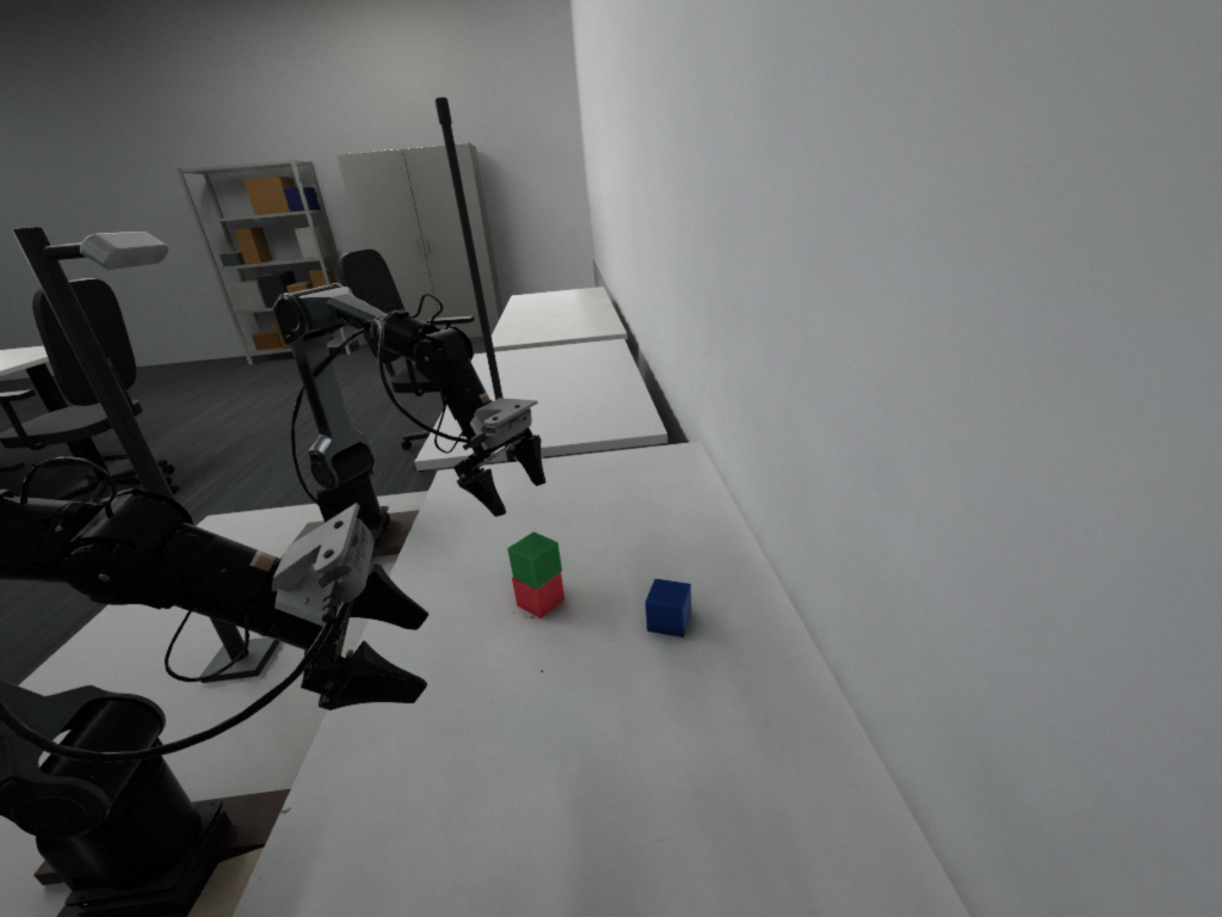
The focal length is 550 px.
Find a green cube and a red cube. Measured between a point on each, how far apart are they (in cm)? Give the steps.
Green cube: at (536, 560), depth ≈ 74.1 cm
Red cube: at (534, 602), depth ≈ 76.9 cm
Difference across the image ≈ 6.4 cm
Depth difference = 76.9 − 74.1 = 2.8 cm
Straight-line distance = √(difference across the image² + depth difference²) = √(6.4² + 2.8²) = 7.0 cm
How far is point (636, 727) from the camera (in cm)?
60.5
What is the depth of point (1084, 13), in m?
0.260
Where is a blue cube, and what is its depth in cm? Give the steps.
Pixel: (664, 597)
Edges: (664, 633), (672, 581)
Apparent size = √((672 − 664)² + (633 − 581)²) = 53 px
True size ≈ 6.8 cm
Depth = focal length × true size / apparent size = 550 × 6.8 / 53 = 70.6 cm
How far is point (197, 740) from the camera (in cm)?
30.2
